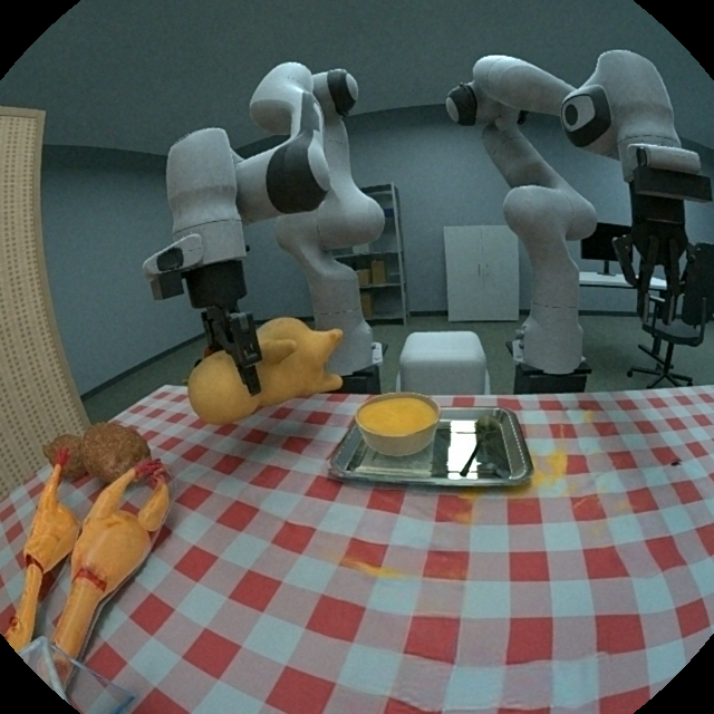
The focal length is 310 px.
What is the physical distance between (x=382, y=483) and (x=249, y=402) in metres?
0.193

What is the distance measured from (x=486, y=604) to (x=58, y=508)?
49.8 centimetres

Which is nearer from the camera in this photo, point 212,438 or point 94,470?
point 94,470

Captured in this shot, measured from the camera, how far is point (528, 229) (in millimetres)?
485

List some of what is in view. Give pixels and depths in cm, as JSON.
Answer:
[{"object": "spoon", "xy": [485, 424], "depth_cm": 44.2}, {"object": "yellow bowl filling", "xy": [367, 418], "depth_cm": 41.3}, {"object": "beige bowl", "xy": [422, 437], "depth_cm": 36.9}, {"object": "yellow chick toy", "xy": [218, 404], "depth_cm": 33.6}, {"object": "yellow rubber chicken", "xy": [121, 505], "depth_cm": 24.2}]

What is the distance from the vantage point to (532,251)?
52.9cm

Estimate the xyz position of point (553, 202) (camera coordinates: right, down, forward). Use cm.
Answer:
(36.9, -29.0, 45.2)

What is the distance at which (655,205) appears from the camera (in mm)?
196

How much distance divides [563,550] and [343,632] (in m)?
0.221

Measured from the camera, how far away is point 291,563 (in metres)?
0.258

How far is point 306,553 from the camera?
27.0 centimetres

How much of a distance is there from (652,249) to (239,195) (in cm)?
51.1

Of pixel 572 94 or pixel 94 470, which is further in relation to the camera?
pixel 94 470

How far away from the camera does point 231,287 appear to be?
333 millimetres

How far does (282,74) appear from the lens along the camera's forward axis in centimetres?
38.7

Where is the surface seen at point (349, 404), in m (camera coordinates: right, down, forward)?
(-0.013, 0.088, 0.573)

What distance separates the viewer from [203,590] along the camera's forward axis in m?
0.219

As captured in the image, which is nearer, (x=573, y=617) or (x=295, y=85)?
(x=573, y=617)
